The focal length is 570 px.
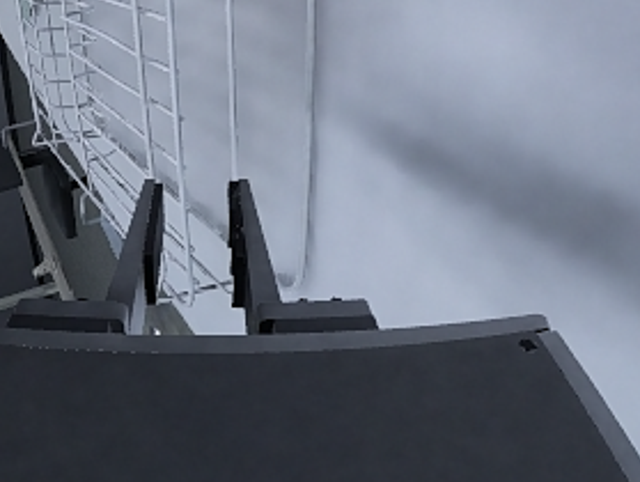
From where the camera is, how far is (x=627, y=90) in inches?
7.03

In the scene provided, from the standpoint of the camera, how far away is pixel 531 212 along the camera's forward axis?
0.231 m

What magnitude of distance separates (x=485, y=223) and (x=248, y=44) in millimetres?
190

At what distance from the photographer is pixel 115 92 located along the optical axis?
55.6 cm

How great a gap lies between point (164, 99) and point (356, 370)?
0.411 meters

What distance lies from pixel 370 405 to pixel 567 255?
0.154m

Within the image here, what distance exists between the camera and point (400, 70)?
0.258 metres

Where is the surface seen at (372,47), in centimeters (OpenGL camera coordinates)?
(2.8, 9.3, -26.5)

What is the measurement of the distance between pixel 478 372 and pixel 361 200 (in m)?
0.208

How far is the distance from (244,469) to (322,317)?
4.6 centimetres

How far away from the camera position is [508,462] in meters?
0.093

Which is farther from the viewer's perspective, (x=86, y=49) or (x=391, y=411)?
(x=86, y=49)

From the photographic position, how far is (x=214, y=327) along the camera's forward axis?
0.548 metres

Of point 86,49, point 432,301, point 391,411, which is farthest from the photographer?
point 86,49

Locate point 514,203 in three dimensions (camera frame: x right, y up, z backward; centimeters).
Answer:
(8.4, 1.4, -23.6)

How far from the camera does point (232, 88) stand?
28.6 centimetres

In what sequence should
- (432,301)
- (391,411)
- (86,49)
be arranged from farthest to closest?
1. (86,49)
2. (432,301)
3. (391,411)

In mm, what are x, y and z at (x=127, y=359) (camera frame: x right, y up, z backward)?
(-37, -24, -105)

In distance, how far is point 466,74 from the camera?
230mm

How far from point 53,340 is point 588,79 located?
19.1cm

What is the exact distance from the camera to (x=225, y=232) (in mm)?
459

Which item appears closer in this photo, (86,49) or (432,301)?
(432,301)
